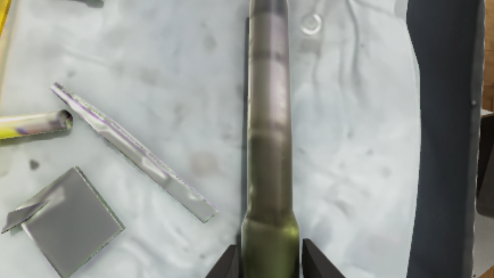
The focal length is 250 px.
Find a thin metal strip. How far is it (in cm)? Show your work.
Location: (187, 194)
Edges: (54, 82), (212, 217)
Span in pixels = √((212 - 54)² + (217 - 82)²) = 208 px
Physical span ≈ 10.6 cm
Depth = focal length · physical span / span in pixels = 250 · 10.6 / 208 = 12.7 cm
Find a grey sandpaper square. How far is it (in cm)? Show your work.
Location: (77, 234)
Edges: (36, 194), (88, 260)
Span in pixels = √((88 - 36)² + (260 - 194)²) = 84 px
Physical span ≈ 4.3 cm
Depth = focal length · physical span / span in pixels = 250 · 4.3 / 84 = 12.8 cm
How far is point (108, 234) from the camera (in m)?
0.120
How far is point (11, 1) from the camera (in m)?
0.133
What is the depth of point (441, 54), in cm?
12.5
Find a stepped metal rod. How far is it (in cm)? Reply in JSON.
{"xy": [269, 139], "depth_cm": 10.3}
